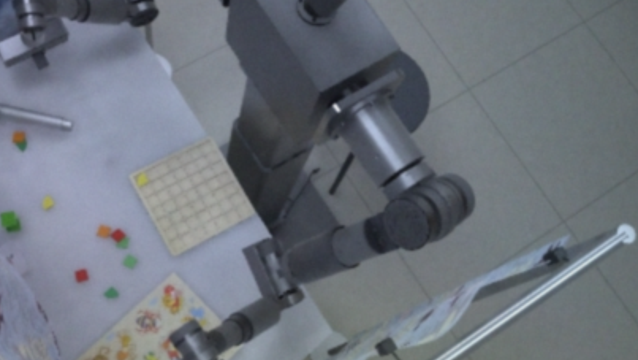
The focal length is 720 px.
Query: the wooden grid board at (201, 175) broader than 0.1 m
Result: Yes.
Query: How far is it from the silver microphone at (45, 119) over to the wooden grid board at (201, 175)? Tell me briefly.
Result: approx 0.38 m
